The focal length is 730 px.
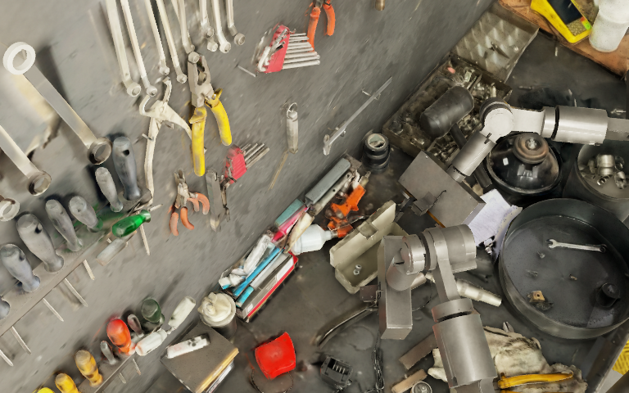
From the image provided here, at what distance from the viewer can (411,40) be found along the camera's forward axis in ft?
5.144

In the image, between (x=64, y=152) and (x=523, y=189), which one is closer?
(x=64, y=152)

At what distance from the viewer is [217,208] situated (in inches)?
46.60

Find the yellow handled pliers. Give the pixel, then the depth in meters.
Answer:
(198, 155), 1.046 meters

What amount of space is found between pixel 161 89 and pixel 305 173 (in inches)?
22.36

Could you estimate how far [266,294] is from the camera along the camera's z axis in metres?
1.448

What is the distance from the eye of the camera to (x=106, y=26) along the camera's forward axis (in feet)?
2.617

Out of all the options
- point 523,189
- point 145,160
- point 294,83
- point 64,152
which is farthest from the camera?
point 523,189

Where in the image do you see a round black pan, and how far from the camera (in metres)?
(578,222), 1.567 metres

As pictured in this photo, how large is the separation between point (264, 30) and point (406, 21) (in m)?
0.514

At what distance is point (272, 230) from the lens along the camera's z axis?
1.475 meters

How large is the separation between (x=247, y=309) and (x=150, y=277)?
29.1 cm

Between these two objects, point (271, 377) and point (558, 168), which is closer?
point (271, 377)

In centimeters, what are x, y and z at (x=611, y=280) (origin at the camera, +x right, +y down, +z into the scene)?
(61.2, 17.3, 151.2)

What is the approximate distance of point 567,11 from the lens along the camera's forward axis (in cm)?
187.7

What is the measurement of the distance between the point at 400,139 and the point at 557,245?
0.413m

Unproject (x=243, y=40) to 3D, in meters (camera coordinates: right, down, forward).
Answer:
(-0.094, -0.208, 0.978)

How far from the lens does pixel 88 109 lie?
84.2 centimetres

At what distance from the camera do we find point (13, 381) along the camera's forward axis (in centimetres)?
100.6

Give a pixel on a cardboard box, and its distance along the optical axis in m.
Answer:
(205, 365), 1.342 m
